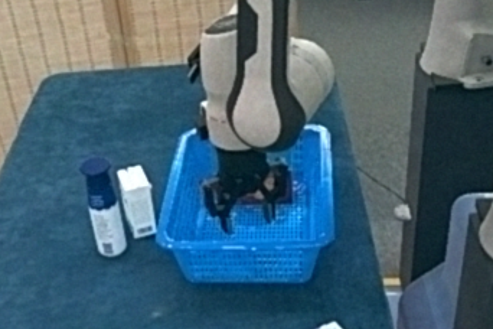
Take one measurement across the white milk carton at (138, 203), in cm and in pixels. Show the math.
True size ≈ 12.0 cm
Edge pixels: (131, 167), (145, 235)
Size in pixels = √((145 − 131)² + (235 − 167)²) = 69 px
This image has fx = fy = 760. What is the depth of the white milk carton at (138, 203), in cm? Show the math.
Depth = focal length × true size / size in pixels = 760 × 12.0 / 69 = 132.2 cm
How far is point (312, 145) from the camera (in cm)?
137.1
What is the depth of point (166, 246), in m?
1.141
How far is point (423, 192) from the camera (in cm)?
144.5
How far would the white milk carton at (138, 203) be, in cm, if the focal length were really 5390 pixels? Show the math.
Depth = focal length × true size / size in pixels = 5390 × 12.0 / 69 = 937.4 cm
